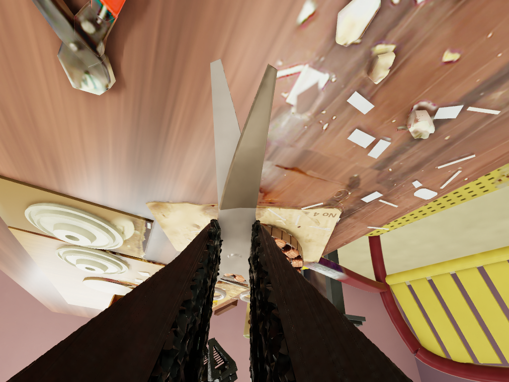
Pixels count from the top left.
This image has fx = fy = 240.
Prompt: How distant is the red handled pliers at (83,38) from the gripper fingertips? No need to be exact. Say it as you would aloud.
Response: fifteen centimetres

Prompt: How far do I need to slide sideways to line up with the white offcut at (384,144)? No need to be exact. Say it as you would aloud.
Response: right by twelve centimetres

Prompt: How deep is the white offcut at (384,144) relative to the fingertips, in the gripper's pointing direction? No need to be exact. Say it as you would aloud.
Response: eleven centimetres

